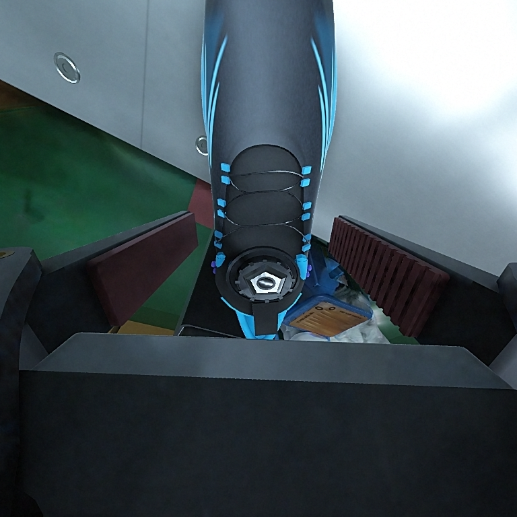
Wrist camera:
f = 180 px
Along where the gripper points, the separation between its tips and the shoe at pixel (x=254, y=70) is 0.5 centimeters.
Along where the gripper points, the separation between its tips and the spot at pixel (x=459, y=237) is 10.5 centimeters.
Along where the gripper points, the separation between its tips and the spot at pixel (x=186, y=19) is 4.8 centimeters.
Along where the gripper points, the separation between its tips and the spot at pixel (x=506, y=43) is 5.1 centimeters.
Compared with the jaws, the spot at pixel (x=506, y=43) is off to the right.
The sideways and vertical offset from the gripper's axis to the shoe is 0.6 centimeters to the left and 8.2 centimeters up.
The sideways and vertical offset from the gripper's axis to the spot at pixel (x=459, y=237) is 25.3 centimeters to the right and 3.9 centimeters down.
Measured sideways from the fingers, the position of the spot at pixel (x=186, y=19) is 5.2 centimeters to the left.
